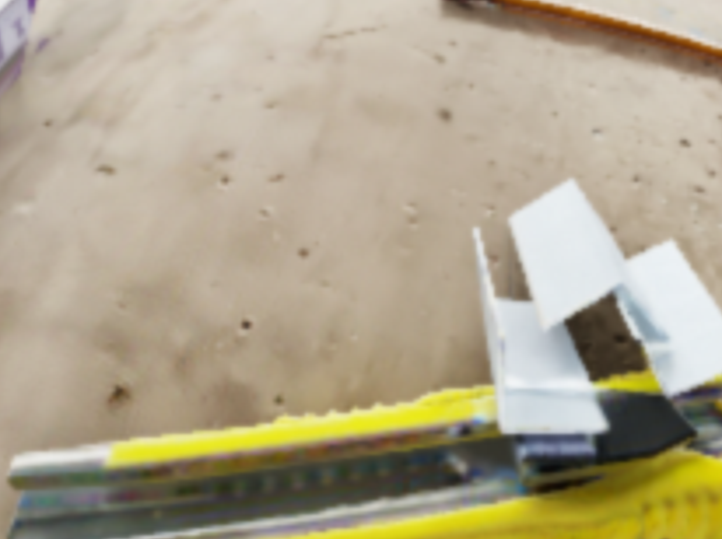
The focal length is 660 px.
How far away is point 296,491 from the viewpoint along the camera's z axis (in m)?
0.11

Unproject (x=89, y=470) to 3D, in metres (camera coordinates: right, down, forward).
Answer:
(-0.046, 0.031, 0.099)

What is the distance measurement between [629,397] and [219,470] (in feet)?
0.24

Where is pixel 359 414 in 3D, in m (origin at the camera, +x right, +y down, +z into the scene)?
(-0.001, 0.024, 0.108)

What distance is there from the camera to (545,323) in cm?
11.8

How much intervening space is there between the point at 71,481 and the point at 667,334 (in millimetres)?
115

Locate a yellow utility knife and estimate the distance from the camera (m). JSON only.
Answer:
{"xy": [271, 502], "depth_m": 0.105}

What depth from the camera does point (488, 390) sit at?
11.1 cm

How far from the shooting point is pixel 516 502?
9.8cm

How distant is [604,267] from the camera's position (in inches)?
4.67

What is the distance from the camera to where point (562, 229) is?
0.14 metres

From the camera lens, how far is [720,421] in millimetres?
116

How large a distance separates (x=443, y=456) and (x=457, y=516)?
0.051 ft

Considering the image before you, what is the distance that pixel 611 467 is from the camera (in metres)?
0.10

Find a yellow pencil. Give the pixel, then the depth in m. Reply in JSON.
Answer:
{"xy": [653, 33], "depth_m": 0.229}

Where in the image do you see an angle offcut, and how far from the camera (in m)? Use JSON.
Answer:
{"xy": [671, 278], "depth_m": 0.133}
